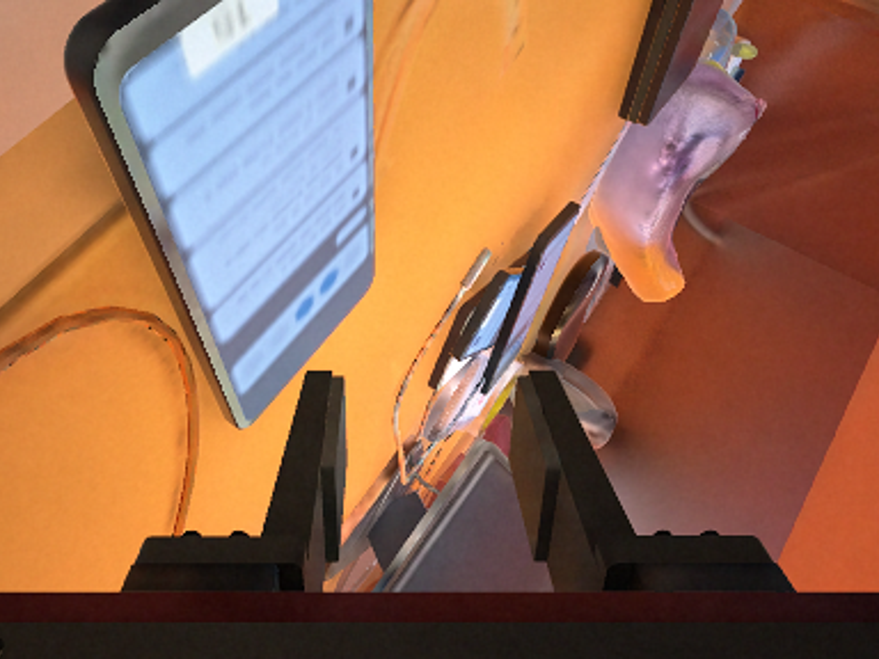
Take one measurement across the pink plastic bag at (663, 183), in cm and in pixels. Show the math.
True span ~ 20.3 cm
Edge pixels: (622, 275), (718, 64)
Apparent span = sqrt((718 - 622)**2 + (275 - 64)**2) = 232 px
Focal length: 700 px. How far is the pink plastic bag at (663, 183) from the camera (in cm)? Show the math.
Depth = focal length * true span / apparent span = 700 * 20.3 / 232 = 61.2 cm
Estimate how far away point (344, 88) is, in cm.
18.8
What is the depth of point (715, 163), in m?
0.595
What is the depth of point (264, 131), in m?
0.167
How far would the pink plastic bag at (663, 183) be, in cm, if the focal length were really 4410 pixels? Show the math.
Depth = focal length * true span / apparent span = 4410 * 20.3 / 232 = 385.9 cm
